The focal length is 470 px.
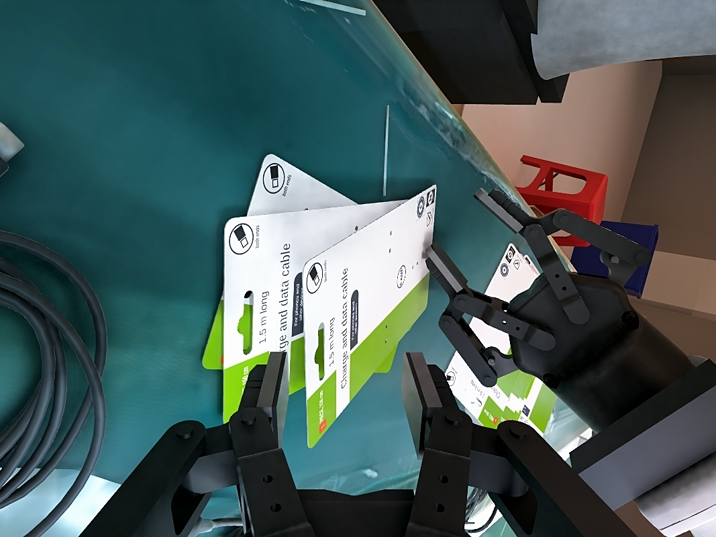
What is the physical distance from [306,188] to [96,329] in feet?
0.386

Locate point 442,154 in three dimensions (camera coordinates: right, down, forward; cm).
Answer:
(6.2, -8.4, 34.8)

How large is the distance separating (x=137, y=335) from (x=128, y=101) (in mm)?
85

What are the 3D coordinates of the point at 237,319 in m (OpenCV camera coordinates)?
(-0.054, 0.023, 0.208)

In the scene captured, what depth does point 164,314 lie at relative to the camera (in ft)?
0.597

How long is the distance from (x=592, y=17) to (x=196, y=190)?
0.358m

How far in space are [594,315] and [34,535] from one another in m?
0.306

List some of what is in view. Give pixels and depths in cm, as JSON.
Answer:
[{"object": "coiled dark grey cable", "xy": [4, 288], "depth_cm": 12.5}, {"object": "fanned card", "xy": [357, 297], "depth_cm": 25.0}, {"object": "green white card", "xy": [507, 416], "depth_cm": 51.0}]

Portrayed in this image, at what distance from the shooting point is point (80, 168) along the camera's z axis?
14.4 cm

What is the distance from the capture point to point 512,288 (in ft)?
1.709

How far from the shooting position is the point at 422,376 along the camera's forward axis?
171 millimetres

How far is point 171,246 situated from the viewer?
178 millimetres

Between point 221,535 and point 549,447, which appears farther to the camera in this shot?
point 221,535

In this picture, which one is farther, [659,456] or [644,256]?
[644,256]

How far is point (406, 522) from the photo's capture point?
0.114 metres

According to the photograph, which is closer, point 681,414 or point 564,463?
point 564,463

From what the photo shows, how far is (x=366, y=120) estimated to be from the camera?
263 mm

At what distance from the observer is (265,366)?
18.0 cm
